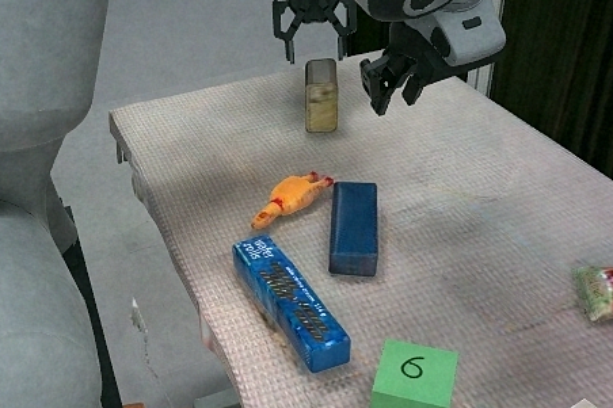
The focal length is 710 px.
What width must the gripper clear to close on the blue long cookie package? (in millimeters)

about 57 mm

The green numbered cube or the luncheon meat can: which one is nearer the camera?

the green numbered cube

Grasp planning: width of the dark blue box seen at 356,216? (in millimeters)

about 58 mm

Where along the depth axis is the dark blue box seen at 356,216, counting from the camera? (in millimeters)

about 920 mm

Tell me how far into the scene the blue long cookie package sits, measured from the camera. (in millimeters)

about 836 mm

